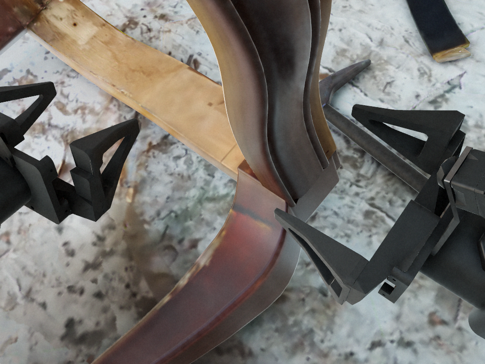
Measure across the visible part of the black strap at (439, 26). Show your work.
Actual size ≈ 4.2 cm
Endpoints: (421, 37), (454, 19)
Size in pixels = sqrt((454 - 421)^2 + (37 - 19)^2) = 38 px
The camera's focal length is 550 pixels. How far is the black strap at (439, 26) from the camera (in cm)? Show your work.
Distance = focal length * actual size / size in pixels = 550 * 4.2 / 38 = 60.8 cm
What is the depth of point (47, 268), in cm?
54.9
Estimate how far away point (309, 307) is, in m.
0.488
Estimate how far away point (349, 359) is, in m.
0.463
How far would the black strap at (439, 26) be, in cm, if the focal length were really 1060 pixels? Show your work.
Distance = focal length * actual size / size in pixels = 1060 * 4.2 / 38 = 117.2 cm
